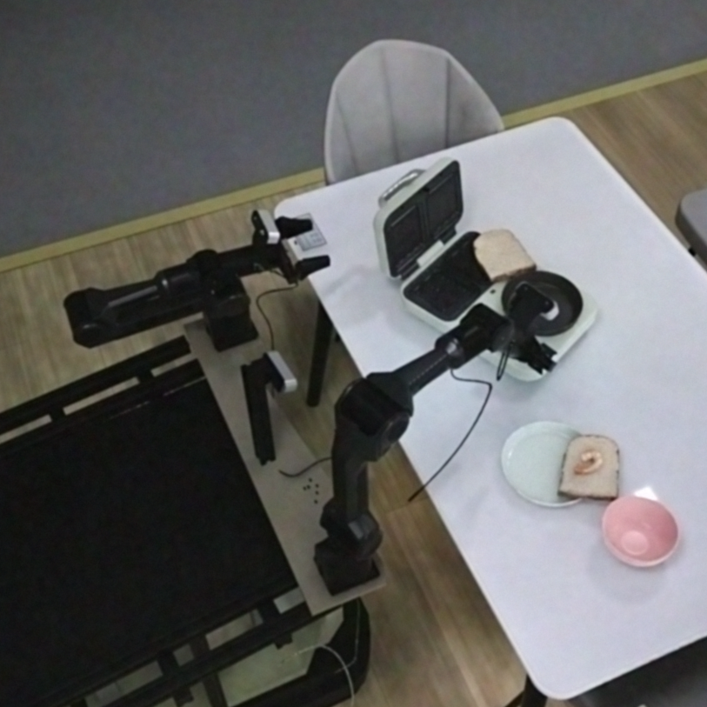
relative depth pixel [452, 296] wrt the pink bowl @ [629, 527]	0.29 m
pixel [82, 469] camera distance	2.00 m
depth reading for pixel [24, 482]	1.98 m
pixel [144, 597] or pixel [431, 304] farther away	Pixel [431, 304]
